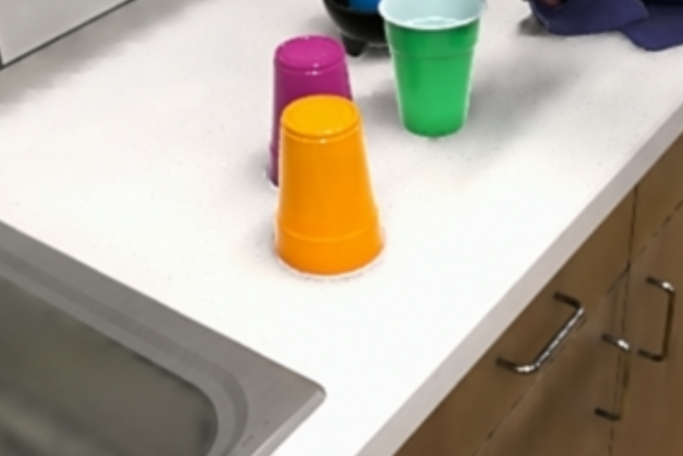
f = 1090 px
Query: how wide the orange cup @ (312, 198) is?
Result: 0.070 meters
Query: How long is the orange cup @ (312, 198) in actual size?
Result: 0.139 meters
